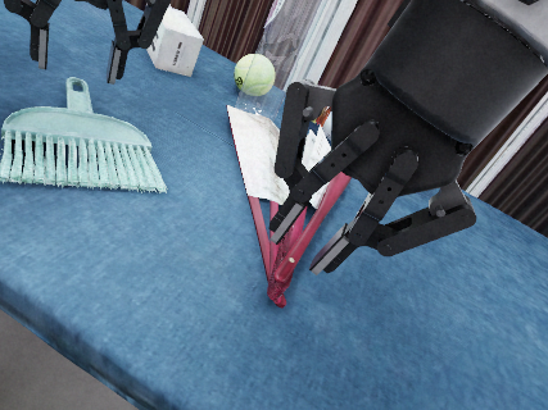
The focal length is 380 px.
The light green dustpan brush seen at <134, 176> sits 33.0 centimeters from the camera.
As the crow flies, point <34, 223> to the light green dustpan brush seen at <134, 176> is 9.1 centimeters.
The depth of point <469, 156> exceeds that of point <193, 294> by 66.3 centimeters.
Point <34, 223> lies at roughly 25.8 centimeters from the camera.
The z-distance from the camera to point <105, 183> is 31.0 centimeters.
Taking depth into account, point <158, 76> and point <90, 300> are 40.3 centimeters apart.
